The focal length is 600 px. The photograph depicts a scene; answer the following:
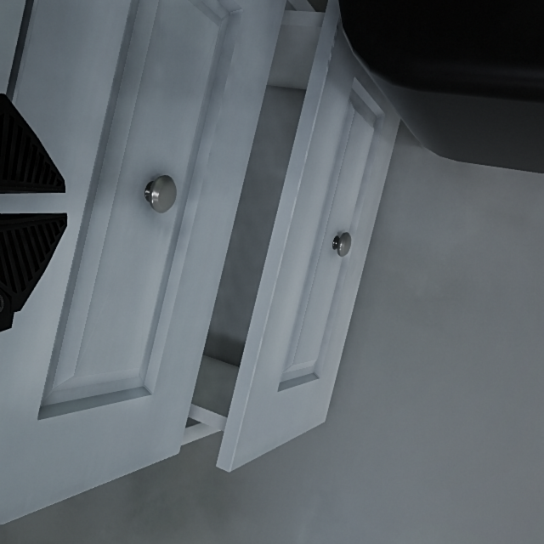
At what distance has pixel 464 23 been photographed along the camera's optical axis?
1.168 ft

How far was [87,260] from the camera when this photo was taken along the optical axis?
0.341m

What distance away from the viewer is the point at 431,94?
38.3cm

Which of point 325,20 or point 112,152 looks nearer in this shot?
point 112,152

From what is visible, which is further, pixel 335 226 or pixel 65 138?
pixel 335 226

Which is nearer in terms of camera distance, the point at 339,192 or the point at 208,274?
the point at 208,274

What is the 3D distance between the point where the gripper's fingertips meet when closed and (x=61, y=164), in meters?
0.111

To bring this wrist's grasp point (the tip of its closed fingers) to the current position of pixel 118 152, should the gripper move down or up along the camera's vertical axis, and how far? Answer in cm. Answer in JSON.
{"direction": "up", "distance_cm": 4.5}

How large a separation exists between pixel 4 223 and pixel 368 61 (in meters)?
0.292

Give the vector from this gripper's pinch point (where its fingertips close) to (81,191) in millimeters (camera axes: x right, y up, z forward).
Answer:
(-19, 20, 120)

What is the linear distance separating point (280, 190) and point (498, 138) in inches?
11.36

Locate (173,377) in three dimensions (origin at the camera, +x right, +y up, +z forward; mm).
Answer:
(-73, -79, 447)

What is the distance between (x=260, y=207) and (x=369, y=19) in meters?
0.337

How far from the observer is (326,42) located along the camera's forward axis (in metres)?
0.453

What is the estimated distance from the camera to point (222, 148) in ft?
1.416

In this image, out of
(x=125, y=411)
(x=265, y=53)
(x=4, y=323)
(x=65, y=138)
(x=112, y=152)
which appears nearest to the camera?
(x=4, y=323)

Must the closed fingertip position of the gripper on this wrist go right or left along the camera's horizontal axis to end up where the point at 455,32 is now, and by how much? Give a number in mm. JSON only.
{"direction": "right", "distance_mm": 192}

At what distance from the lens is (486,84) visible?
0.355 meters

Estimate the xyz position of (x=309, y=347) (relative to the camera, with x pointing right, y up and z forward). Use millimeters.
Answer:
(36, -71, 567)

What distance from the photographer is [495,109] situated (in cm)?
38.2

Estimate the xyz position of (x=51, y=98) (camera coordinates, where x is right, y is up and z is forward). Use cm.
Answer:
(-10.6, 8.3, 28.6)

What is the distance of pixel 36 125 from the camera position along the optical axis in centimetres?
28.2

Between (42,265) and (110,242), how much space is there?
0.170m

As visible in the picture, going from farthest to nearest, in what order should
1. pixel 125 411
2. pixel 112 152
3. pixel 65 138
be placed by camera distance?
pixel 125 411
pixel 112 152
pixel 65 138

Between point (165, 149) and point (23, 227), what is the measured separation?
215 millimetres

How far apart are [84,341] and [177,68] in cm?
17.4

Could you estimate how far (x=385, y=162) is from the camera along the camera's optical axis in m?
0.643
